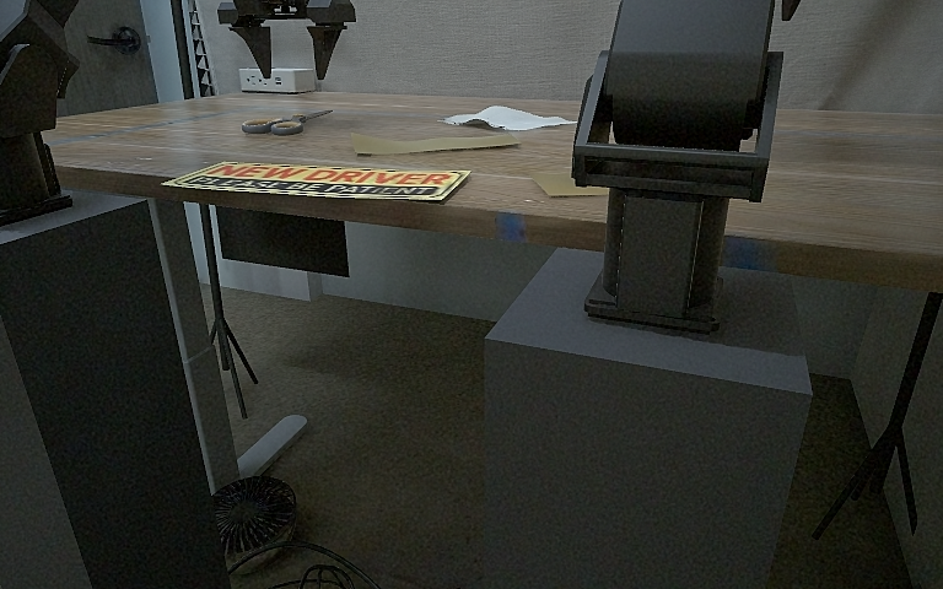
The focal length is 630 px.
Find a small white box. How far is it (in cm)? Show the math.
Location: (254, 77)
Endpoints: (240, 80), (314, 80)
Apparent span = 314 - 240 = 74 px
True span ≈ 15.3 cm
Depth = focal length * true span / apparent span = 630 * 15.3 / 74 = 130.3 cm
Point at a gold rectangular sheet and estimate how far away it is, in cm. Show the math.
Location: (462, 142)
Endpoints: (352, 143), (514, 144)
Apparent span = sqrt((514 - 352)^2 + (144 - 143)^2) = 162 px
True span ≈ 18.7 cm
Depth = focal length * true span / apparent span = 630 * 18.7 / 162 = 72.7 cm
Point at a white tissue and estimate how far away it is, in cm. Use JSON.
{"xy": [500, 118], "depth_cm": 94.0}
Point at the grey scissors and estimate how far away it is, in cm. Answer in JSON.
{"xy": [263, 128], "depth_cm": 83.1}
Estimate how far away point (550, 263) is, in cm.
39.2
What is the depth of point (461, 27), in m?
1.191
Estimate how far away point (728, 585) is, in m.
0.302
